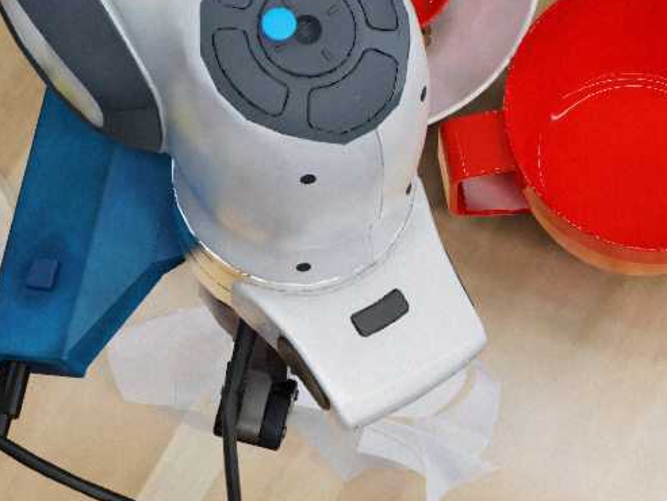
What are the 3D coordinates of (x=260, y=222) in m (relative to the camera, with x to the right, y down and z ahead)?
(-0.025, -0.009, 1.035)

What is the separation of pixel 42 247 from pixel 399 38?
211mm

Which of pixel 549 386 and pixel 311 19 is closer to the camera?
pixel 311 19

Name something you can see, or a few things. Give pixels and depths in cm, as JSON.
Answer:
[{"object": "large red cup", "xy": [633, 153], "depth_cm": 144.9}]

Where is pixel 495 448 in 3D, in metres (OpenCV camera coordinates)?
(0.074, 0.091, 1.404)

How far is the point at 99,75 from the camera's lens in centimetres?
103.2

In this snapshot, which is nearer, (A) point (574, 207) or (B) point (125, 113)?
(B) point (125, 113)

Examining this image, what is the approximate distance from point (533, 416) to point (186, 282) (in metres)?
0.173

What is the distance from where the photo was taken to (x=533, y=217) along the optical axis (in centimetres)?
144.2

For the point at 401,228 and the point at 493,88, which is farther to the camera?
the point at 493,88

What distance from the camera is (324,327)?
110.1 centimetres

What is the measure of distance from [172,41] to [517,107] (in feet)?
1.449

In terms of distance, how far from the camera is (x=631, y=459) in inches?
55.24

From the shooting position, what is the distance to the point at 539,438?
1.406 m

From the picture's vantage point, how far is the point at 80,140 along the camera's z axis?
1156mm

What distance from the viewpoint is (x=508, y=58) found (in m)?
1.388

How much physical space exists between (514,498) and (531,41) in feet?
0.684

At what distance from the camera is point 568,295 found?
4.690ft
